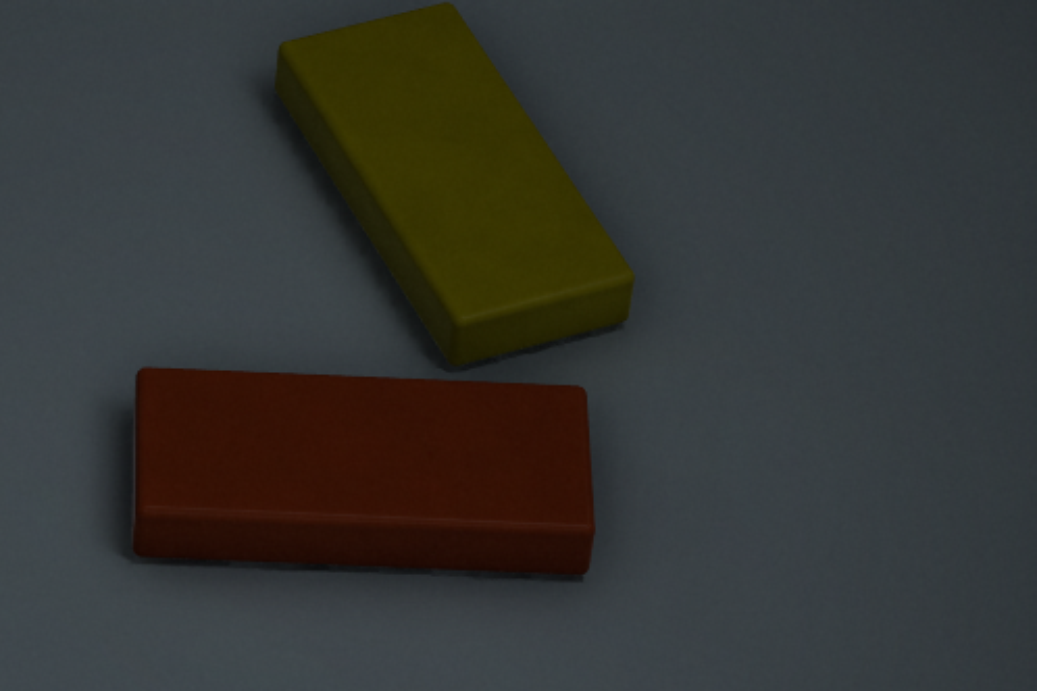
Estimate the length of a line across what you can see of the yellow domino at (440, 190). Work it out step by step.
Real span ≈ 2.1 cm
Edges: (368, 236), (536, 129)
Span in pixels = √((536 − 368)² + (236 − 129)²) = 199 px
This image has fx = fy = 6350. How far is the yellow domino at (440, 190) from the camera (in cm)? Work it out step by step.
Distance = focal length × real span / span in pixels = 6350 × 2.1 / 199 = 67.0 cm
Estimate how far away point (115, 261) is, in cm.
62.2
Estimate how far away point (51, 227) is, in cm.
62.5
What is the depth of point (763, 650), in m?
0.592
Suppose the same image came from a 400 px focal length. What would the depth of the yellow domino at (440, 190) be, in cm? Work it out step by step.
Distance = focal length × real span / span in pixels = 400 × 2.1 / 199 = 4.2 cm
